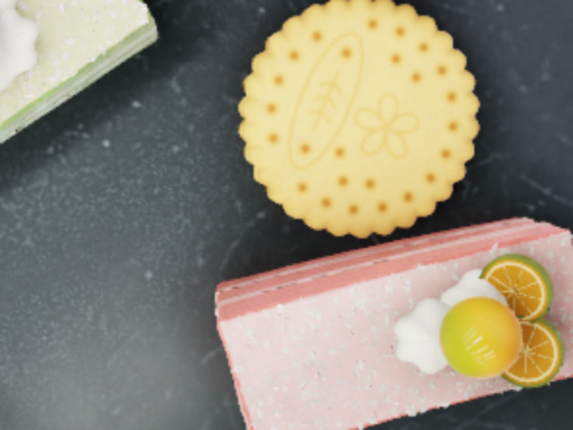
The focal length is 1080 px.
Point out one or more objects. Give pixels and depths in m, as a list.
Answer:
- pink cake slice (378,312): 0.196 m
- round scalloped cookie (322,97): 0.213 m

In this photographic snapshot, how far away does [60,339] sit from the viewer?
0.22m

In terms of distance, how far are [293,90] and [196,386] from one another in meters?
0.07

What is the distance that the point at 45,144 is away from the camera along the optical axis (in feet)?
0.71

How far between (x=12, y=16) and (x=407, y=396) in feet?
0.32

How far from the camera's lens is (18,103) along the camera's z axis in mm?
184

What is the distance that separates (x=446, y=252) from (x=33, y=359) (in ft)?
0.28

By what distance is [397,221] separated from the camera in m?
0.22

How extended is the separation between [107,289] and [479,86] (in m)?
0.09

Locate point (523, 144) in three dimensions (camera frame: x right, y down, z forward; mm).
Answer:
(50, -15, 230)

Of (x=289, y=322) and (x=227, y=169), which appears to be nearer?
(x=289, y=322)

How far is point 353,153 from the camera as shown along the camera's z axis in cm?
21.5

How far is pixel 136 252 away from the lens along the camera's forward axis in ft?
0.72

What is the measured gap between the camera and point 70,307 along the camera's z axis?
219 millimetres

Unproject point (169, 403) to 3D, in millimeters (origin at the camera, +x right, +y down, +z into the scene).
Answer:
(-24, 39, 224)

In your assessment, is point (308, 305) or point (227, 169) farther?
point (227, 169)

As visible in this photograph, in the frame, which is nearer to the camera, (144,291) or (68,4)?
(68,4)

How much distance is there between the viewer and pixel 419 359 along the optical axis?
0.19 meters
